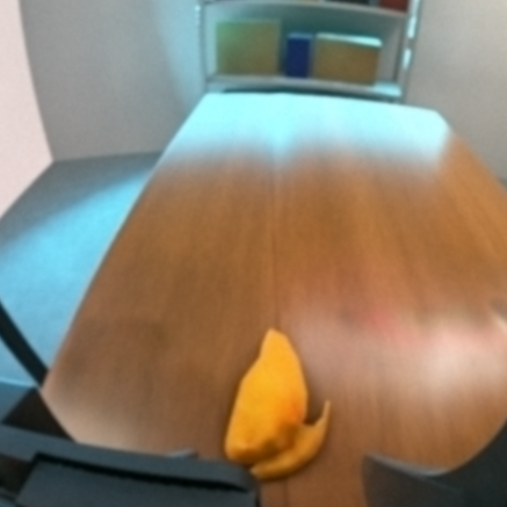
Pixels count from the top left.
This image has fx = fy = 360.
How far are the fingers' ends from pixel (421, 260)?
22.5 cm
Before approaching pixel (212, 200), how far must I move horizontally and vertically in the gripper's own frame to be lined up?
left: 7.5 cm, up: 7.3 cm
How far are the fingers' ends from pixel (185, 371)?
9.7 cm
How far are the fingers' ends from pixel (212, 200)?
27.9 cm
